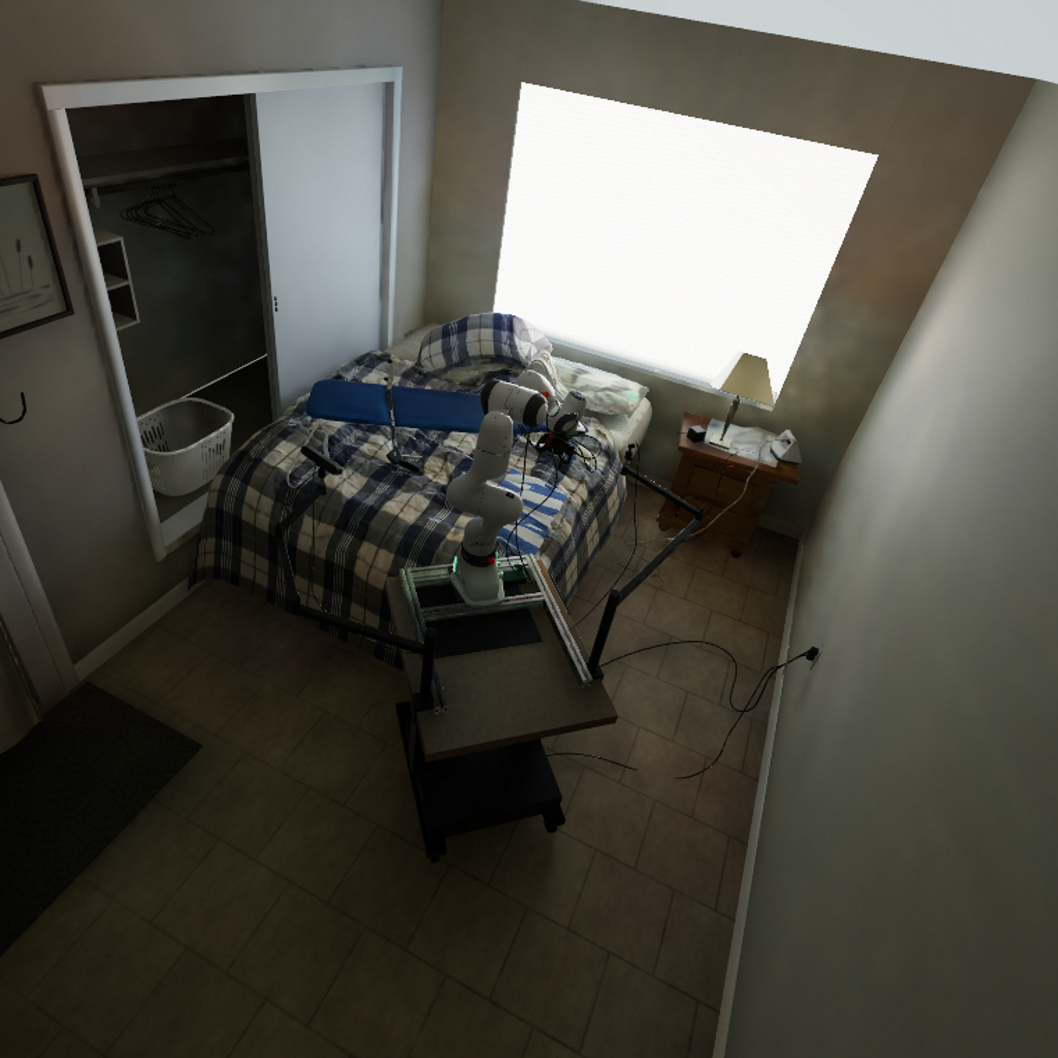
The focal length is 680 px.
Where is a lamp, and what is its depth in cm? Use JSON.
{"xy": [744, 369], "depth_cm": 339.4}
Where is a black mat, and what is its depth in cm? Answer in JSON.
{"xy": [471, 629], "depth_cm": 226.8}
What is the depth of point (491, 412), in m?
2.087
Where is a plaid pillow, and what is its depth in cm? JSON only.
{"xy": [492, 332], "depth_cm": 362.0}
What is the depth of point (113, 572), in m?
2.746
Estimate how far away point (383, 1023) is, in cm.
201.6
